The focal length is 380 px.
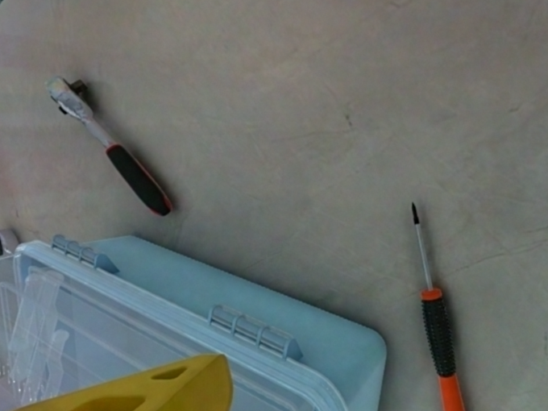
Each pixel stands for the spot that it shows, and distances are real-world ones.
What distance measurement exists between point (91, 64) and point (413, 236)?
0.304 m

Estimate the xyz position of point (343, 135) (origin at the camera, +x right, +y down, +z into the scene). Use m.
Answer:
(0.042, -0.040, 0.218)

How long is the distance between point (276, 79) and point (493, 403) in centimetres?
22.5

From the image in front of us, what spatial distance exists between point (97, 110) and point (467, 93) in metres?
0.307

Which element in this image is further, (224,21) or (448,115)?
(224,21)

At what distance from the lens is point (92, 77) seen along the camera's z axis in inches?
14.42

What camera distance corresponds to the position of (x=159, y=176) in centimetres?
33.2

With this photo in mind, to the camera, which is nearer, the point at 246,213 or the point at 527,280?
the point at 527,280

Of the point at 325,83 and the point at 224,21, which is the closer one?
the point at 325,83

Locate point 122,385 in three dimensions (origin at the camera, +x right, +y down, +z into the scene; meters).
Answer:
(-0.028, 0.035, 0.083)

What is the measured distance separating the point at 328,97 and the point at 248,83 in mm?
61

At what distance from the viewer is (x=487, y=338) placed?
17.9 centimetres

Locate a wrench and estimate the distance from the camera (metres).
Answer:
[129,167], 0.325 metres

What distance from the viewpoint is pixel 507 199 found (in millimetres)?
163

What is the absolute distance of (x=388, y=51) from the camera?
0.193 meters

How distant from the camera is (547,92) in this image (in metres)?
0.146

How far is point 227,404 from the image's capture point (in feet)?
0.318

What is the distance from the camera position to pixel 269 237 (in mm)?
268
